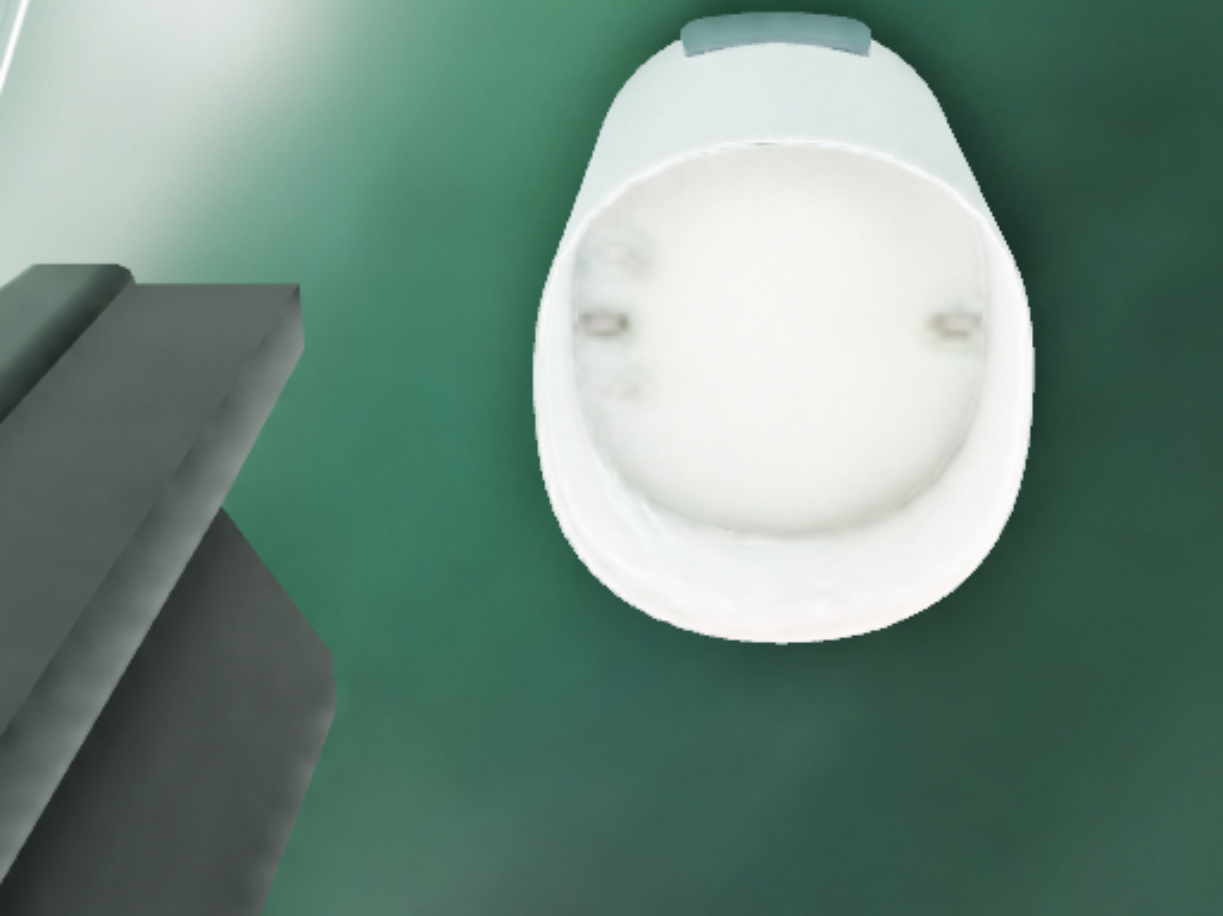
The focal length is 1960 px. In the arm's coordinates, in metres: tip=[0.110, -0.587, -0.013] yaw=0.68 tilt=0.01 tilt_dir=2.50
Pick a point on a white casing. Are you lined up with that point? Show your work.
White casing: pixel (688, 448)
Going straight down, the gripper lands at: (798, 297)
Gap right in the image ~ -0.007 m
Gap up in the image ~ -0.010 m
Image right, in the arm's axes = (cos(yaw), sin(yaw)) = (cos(0.68), sin(0.68)) = (0.778, 0.629)
Image up, in the arm's axes = (-sin(yaw), cos(yaw)) = (-0.629, 0.778)
Move = gap right * image right + gap up * image up = -0.007 * (0.778, 0.629) + (-0.010) * (-0.629, 0.778) = (0.001, -0.012) m
Goal = tip + move = (0.110, -0.587) + (0.001, -0.012) = (0.111, -0.599) m
Length of the move = sqrt(0.001**2 + (-0.012)**2) = 0.012 m
Lined up (within 0.02 m)? 0.012 < 0.02, so yes
